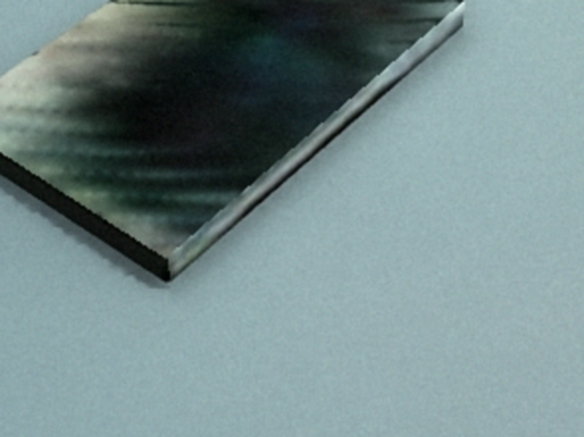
(1) How far is the spot at <8, 80> located from the dark rectangular slab at <111, 109>, in inches? Answer in JSON.
Solution: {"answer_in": 1.5}
(2) how far between the spot at <80, 220> and the spot at <99, 224>
Give it in inches. Answer in JSON.
Solution: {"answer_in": 0.4}
(3) I want to know how far the spot at <8, 80> is from the camera. Give it in inches. Answer in JSON.
Solution: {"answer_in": 19.5}
(4) What's the as-the-crow-flies distance from the spot at <200, 176> to the spot at <90, 218>, in inches? Answer in JSON.
Solution: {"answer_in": 1.4}
(5) For this image, determine the depth of the spot at <200, 176>. Give it in inches. Answer in JSON.
Solution: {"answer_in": 18.2}
(6) How far away from the viewer does the dark rectangular slab at <111, 109> sit, in inches? Answer in JSON.
Solution: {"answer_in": 19.1}
(7) Estimate the camera's range to the spot at <90, 218>. Give it in inches. Answer in JSON.
Solution: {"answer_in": 18.0}
